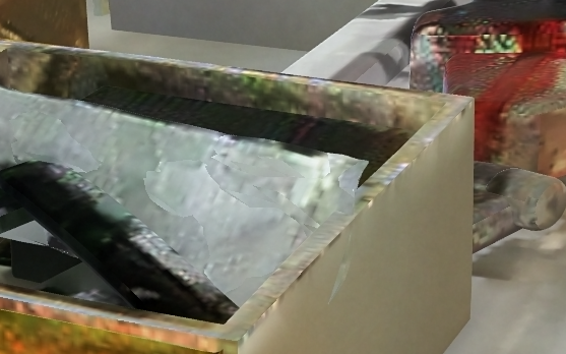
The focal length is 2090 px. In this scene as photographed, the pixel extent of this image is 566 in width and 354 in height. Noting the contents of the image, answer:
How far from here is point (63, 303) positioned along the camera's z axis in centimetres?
40.9

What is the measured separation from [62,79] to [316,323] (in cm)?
14.1

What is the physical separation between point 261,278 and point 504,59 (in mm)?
203

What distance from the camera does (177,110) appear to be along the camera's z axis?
0.521 m

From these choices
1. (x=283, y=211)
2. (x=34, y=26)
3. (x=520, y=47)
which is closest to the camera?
(x=283, y=211)

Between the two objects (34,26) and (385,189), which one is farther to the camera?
(34,26)

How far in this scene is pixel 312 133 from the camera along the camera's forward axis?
50.4cm

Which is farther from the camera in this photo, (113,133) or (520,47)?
(520,47)

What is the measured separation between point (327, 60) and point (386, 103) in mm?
183

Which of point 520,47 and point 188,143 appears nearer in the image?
point 188,143

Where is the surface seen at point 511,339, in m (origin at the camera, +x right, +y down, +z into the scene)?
(0.056, 0.040, 0.511)

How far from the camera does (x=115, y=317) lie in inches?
15.87

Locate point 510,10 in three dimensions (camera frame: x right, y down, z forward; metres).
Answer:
(0.070, -0.051, 0.641)

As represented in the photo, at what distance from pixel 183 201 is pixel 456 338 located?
92 millimetres

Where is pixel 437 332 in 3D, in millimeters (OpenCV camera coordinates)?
(37, 37, 498)

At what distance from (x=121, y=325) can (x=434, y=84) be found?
0.252m

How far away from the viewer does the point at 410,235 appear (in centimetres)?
47.0

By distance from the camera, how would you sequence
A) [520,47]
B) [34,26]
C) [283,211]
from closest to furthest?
[283,211] < [520,47] < [34,26]

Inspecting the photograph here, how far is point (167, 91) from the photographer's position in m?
0.528

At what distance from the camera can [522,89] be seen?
59.9cm

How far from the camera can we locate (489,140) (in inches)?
23.28

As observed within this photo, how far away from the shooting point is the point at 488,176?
577 mm
